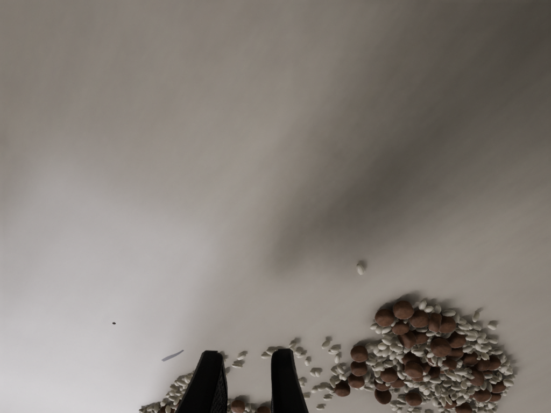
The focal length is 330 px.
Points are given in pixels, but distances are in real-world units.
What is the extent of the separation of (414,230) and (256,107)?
0.07 meters

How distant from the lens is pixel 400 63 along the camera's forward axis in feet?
0.28

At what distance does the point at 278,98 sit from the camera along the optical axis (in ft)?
0.30

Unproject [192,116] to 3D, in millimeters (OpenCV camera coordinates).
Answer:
(-23, -25, 93)

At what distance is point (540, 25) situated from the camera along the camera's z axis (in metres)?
0.08

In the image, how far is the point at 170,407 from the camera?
6.69 inches

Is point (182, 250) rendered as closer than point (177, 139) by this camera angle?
No

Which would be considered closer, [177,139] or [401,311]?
[177,139]

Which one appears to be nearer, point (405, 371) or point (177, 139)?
point (177, 139)

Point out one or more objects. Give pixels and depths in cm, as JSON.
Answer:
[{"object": "bean", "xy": [385, 319], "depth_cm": 13.2}]

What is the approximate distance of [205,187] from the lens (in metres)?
0.10

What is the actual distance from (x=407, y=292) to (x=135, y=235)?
104 mm

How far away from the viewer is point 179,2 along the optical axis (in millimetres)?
79

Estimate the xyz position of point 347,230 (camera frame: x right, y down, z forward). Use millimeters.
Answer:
(25, 8, 114)

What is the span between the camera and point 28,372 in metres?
0.16

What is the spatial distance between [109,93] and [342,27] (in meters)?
0.06

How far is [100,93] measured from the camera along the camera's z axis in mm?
90

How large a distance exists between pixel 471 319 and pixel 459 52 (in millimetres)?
108
